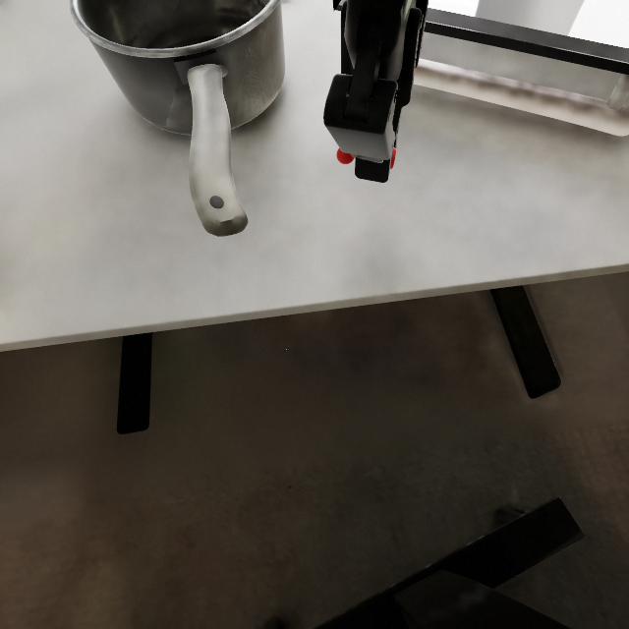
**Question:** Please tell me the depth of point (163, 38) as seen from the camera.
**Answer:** 39.7 cm.

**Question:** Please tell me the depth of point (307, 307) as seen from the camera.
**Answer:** 29.7 cm.

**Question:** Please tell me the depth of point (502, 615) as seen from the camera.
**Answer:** 42.9 cm.

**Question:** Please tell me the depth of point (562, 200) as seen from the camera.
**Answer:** 31.8 cm.

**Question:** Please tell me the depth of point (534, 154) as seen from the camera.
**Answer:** 33.6 cm.

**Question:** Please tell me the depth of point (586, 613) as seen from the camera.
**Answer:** 83.0 cm.

